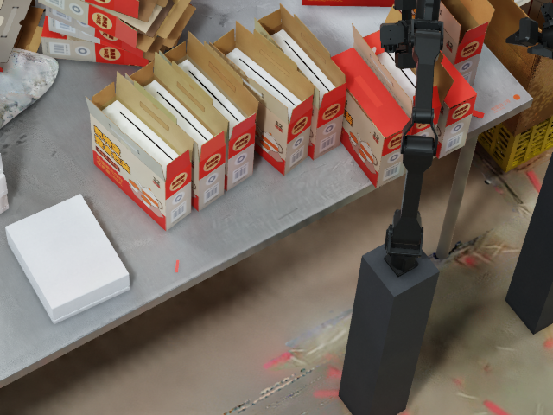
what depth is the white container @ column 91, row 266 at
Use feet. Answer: I'd say 13 feet.
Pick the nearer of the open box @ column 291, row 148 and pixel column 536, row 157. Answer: The open box @ column 291, row 148 is closest.
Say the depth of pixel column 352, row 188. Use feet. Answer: About 14 feet from the camera.
